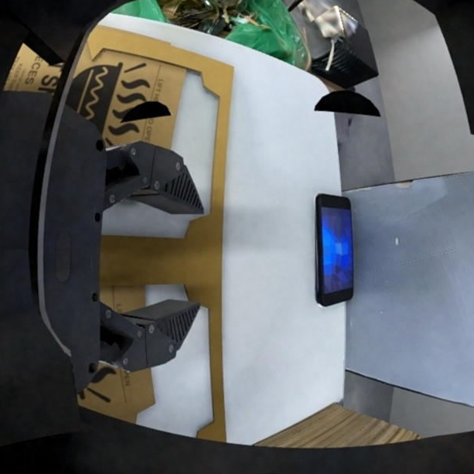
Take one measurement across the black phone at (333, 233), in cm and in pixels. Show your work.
Real size ≈ 17.0 cm
Endpoints: (332, 194), (336, 303)
Size in pixels = √((336 - 332)² + (303 - 194)²) = 109 px
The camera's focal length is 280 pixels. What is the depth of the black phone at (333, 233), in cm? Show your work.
Depth = focal length · real size / size in pixels = 280 · 17.0 / 109 = 43.7 cm
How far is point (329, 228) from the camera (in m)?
0.413
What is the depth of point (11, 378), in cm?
1.3
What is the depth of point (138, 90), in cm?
23.8
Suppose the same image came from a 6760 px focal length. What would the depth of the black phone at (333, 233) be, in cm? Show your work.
Depth = focal length · real size / size in pixels = 6760 · 17.0 / 109 = 1054.3 cm
